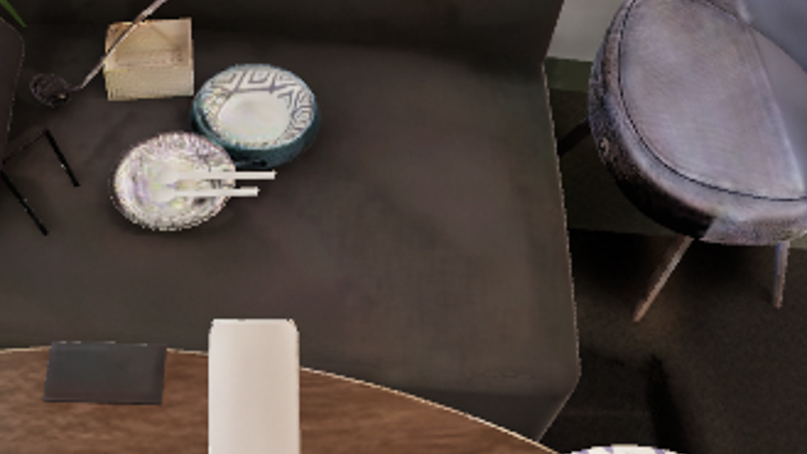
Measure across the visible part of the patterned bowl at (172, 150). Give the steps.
Physical size ~ 18.2 cm
Edge pixels: (108, 181), (235, 181)
Apparent size = 235 - 108 = 127 px
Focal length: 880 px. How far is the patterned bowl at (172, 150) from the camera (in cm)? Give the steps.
Distance from the camera = focal length * physical size / apparent size = 880 * 18.2 / 127 = 126.1 cm
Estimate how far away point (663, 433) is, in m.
1.52
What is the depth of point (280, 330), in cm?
9.9
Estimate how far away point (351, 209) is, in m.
1.26
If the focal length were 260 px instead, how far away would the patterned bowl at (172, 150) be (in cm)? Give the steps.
Distance from the camera = focal length * physical size / apparent size = 260 * 18.2 / 127 = 37.3 cm
